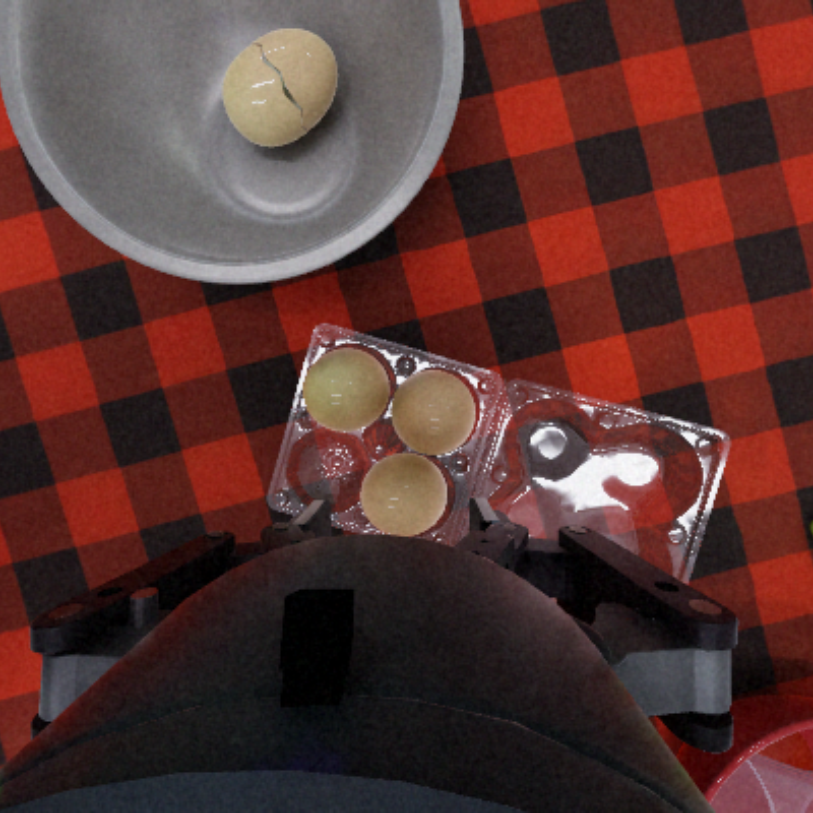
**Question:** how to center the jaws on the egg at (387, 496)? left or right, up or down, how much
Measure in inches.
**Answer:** To aim the arm at the egg at (387, 496), jog it 0.3 inches to the left and 0.2 inches up.

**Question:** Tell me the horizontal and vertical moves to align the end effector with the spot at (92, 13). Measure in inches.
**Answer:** The horizontal and vertical correction to target the spot at (92, 13) is 5.8 inches to the left and 9.2 inches up.

